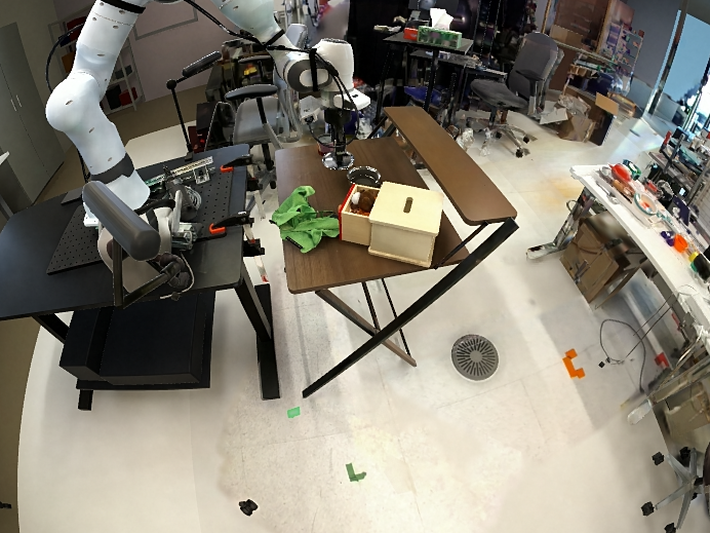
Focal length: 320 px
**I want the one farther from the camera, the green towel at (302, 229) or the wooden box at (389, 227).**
Comparing how far the green towel at (302, 229) and the wooden box at (389, 227) are from the camera, the farther is the green towel.

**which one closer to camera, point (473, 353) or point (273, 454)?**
For point (473, 353) versus point (273, 454), closer to the camera is point (273, 454).

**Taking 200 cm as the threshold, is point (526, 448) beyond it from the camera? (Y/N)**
N

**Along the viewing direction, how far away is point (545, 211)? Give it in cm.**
From where the picture was taken, point (545, 211) is about 196.0 cm away.

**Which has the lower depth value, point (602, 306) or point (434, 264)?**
Measured from the camera, the closer of point (602, 306) and point (434, 264) is point (434, 264).

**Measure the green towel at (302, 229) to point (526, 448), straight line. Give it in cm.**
The 3D distance between the green towel at (302, 229) and point (526, 448) comes to 122.6 cm.

